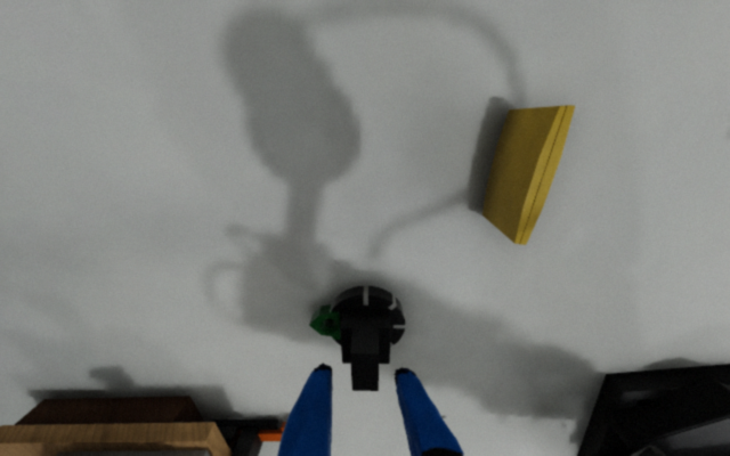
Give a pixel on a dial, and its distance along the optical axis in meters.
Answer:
(371, 330), 0.112 meters

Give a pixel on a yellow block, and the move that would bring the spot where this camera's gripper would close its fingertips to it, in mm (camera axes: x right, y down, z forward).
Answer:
(534, 153), offset (54, -88, -34)

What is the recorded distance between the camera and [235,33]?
8.5 centimetres

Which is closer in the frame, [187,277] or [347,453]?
[187,277]

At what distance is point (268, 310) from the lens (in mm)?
138

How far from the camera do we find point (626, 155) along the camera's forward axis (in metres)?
0.099

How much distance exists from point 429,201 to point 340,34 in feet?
0.234

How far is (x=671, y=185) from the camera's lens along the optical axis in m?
0.103

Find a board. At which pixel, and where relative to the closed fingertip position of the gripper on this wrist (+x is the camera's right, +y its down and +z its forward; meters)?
[162, 420], offset (-0.129, 0.059, 0.046)

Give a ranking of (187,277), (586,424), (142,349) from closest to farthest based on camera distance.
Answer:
(187,277), (142,349), (586,424)

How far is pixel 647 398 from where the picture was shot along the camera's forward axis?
0.471ft

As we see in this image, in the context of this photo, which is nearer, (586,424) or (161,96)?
(161,96)

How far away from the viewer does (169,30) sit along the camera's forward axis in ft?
0.280

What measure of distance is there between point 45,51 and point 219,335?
14.6cm

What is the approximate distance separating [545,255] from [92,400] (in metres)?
0.305

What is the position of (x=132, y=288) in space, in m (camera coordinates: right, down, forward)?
(-0.129, 0.034, 0.134)

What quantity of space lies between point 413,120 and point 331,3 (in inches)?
1.85

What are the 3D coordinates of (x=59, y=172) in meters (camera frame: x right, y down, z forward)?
(-0.136, -0.025, 0.108)

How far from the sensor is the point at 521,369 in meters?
0.153

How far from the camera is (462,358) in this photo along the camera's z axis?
0.491ft
